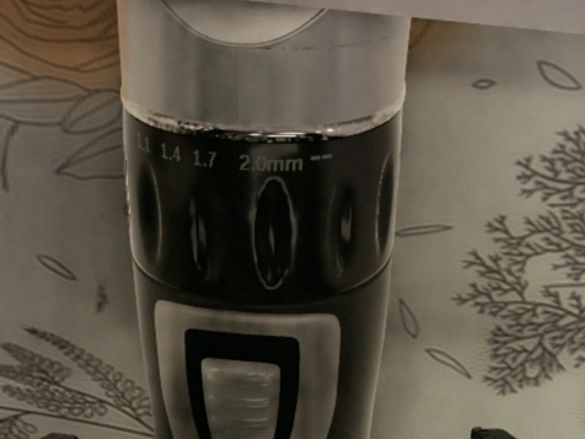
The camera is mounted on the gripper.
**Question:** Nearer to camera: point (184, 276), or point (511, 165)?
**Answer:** Comparing point (184, 276) with point (511, 165), the nearer to the camera is point (184, 276).

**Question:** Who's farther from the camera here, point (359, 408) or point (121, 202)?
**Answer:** Seen from the camera, of point (359, 408) and point (121, 202) the further one is point (121, 202).

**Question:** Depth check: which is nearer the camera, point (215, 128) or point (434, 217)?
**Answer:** Between point (215, 128) and point (434, 217), the one closer to the camera is point (215, 128).

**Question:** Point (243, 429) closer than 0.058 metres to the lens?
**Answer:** no

